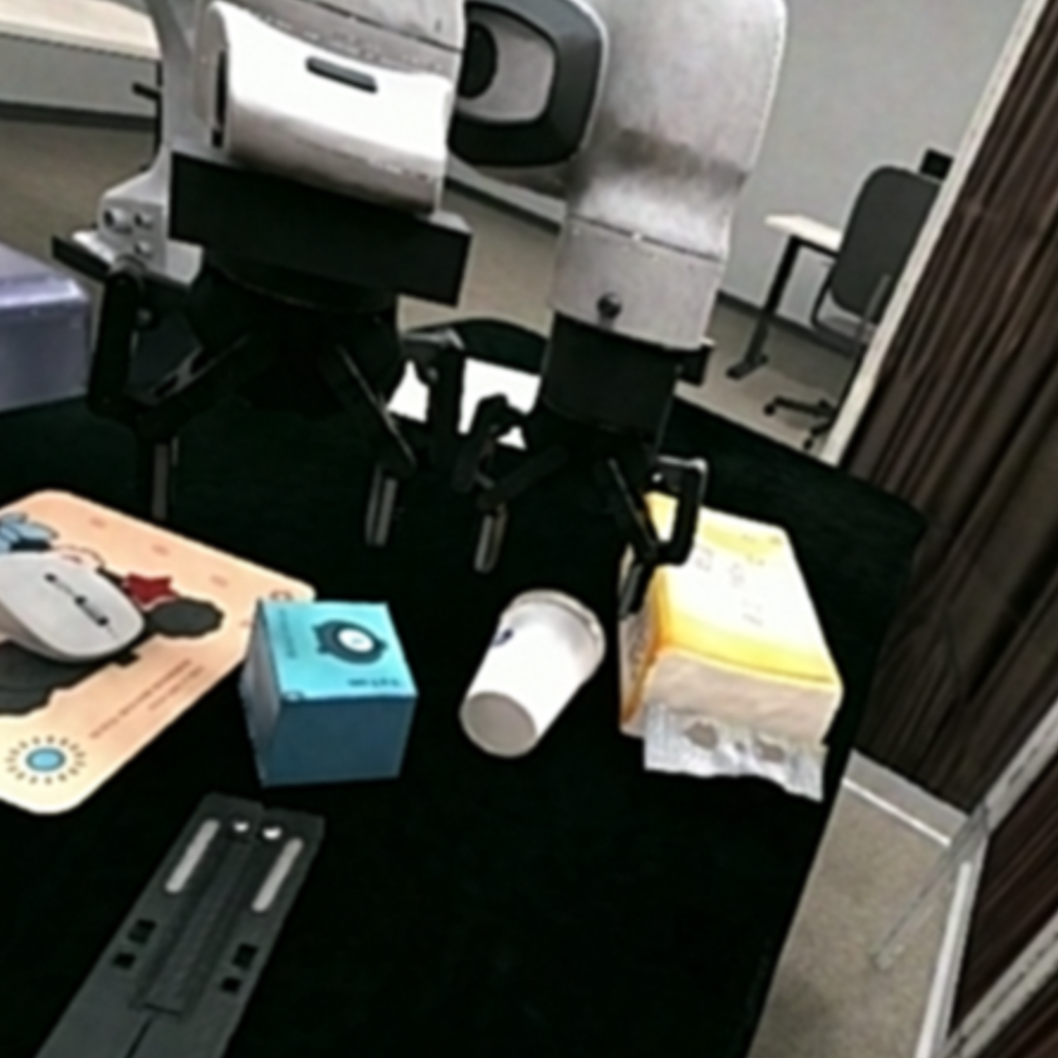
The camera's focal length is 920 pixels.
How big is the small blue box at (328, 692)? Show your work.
True size: about 10.6 cm
Edges: (322, 602), (334, 781)
Size in the image = sqrt((334 - 322)^2 + (781 - 602)^2) = 179 px
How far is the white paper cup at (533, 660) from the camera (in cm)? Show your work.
True size: about 10.7 cm
Edges: (471, 736), (575, 611)
Size in the image = sqrt((575 - 471)^2 + (736 - 611)^2) = 163 px
Depth = focal length * true size / size in the image = 920 * 10.7 / 163 = 60.4 cm
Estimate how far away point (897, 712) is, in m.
1.432
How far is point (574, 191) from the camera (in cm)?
46.2
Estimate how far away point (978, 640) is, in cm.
132.8
